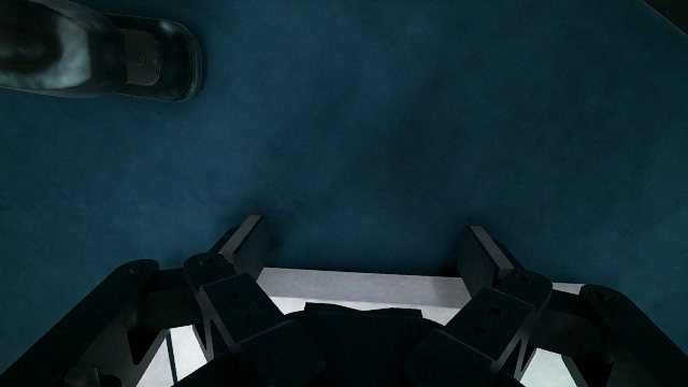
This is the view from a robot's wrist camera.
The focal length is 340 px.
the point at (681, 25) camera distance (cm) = 33.0
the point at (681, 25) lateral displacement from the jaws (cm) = 30.8 to the right
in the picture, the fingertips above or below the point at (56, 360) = above
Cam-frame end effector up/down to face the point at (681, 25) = up
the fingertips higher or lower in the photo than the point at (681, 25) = lower
